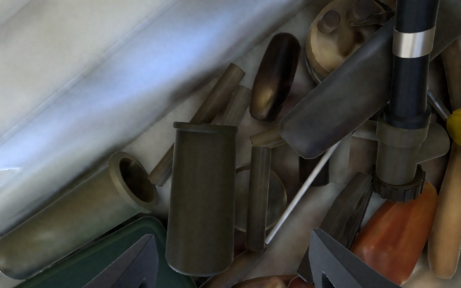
est. length of the glossy dark brown capsule at (281, 60) = 6.8cm
the dark olive-brown bar at (256, 160) width estimate = 1.5cm
longest side of the dark olive-brown bar at (256, 160) = 7.7cm
